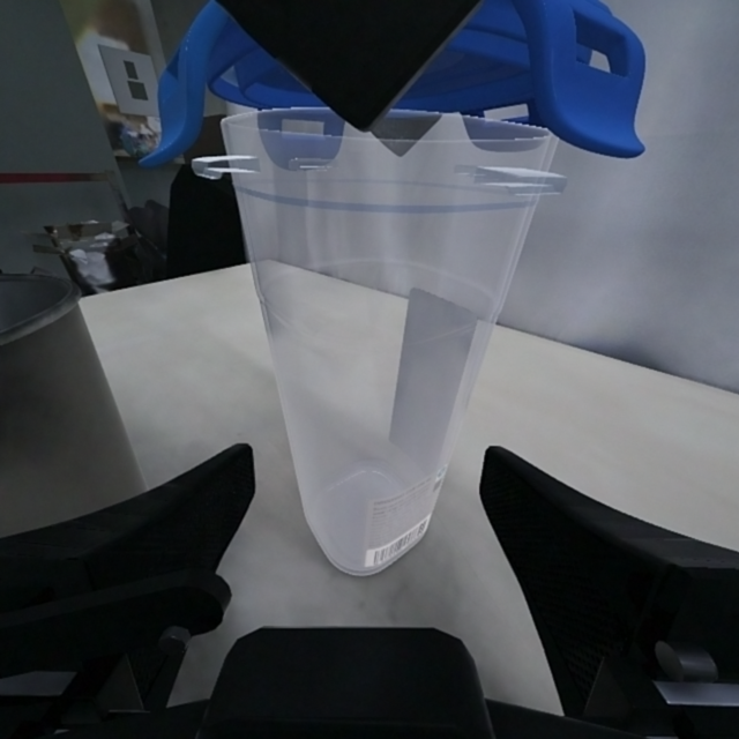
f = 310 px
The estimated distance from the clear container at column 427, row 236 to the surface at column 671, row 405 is 31.8 centimetres.
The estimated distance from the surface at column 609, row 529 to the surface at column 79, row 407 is 15.3 centimetres.
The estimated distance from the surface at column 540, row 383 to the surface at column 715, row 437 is 11.8 centimetres.
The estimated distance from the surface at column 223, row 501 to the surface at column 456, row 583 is 11.4 centimetres.
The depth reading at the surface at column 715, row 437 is 22.7 centimetres.
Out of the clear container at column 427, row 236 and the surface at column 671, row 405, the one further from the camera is the surface at column 671, row 405.
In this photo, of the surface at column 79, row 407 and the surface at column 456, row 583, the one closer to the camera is the surface at column 79, row 407.
